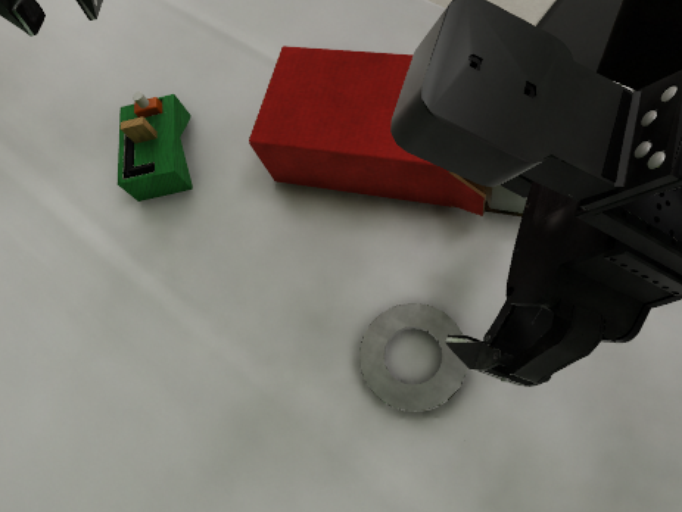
How far away from the viewer does the washer at (x=414, y=395) sit?
[1] 1513 millimeters
[2] 2995 millimeters
[3] 764 millimeters
[4] 386 millimeters
Answer:
4
Estimate how far from the lens the spot at (x=554, y=143) is.
[1] 168 millimeters
[2] 84 millimeters
[3] 119 millimeters
[4] 59 millimeters
Answer:
1
Who's farther from the camera here, the spot at (x=414, y=230) or the spot at (x=87, y=65)?
[1] the spot at (x=414, y=230)
[2] the spot at (x=87, y=65)
Answer:
2
At what distance from the camera does the hex key at (x=128, y=172) appear?
[1] 1047 millimeters
[2] 479 millimeters
Answer:
2
Next: the spot at (x=58, y=15) or the green notched block at (x=167, y=127), which is closer to the camera?
[1] the green notched block at (x=167, y=127)
[2] the spot at (x=58, y=15)
Answer:
1
Is the spot at (x=339, y=202) or the spot at (x=647, y=225) the nearer one?
[1] the spot at (x=647, y=225)
[2] the spot at (x=339, y=202)
Answer:
1
